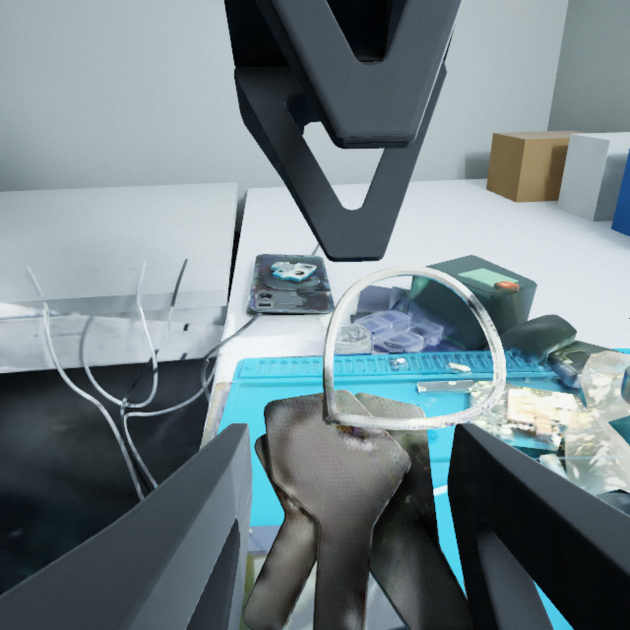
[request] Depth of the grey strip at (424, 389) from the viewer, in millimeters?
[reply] Roughly 268 millimetres.
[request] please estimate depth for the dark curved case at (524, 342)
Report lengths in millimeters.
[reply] Roughly 301 millimetres.
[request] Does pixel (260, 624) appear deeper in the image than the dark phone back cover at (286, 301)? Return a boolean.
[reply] False
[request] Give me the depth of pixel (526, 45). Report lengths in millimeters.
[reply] Roughly 969 millimetres.
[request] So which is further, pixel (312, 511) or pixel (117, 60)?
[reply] Pixel (117, 60).
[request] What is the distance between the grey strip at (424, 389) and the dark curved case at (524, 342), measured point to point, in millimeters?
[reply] Roughly 79 millimetres.
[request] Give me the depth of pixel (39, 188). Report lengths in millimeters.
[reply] Roughly 972 millimetres.
